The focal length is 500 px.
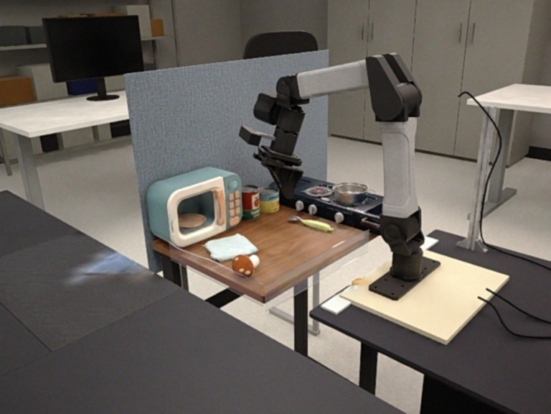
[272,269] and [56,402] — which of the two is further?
[272,269]

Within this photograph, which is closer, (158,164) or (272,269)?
(272,269)

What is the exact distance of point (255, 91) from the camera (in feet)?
4.773

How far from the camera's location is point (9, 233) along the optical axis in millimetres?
1243

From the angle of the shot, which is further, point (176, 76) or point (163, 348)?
point (176, 76)

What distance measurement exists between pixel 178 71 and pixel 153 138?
0.578 feet

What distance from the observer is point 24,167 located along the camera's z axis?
2.664m

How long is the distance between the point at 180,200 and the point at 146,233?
155mm

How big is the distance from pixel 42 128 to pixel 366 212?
173.4 cm

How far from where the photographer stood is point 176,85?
125.1 cm

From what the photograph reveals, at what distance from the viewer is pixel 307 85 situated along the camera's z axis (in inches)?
42.24

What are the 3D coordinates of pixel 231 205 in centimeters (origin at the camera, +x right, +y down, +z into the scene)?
(-11.7, -0.5, 133.0)

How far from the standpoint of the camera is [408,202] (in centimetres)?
101.1

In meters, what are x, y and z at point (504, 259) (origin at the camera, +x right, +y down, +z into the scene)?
(0.533, 0.123, 1.174)

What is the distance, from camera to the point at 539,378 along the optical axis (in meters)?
0.802

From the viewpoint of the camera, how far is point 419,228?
1060mm

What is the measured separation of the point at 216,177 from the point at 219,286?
121.8 cm
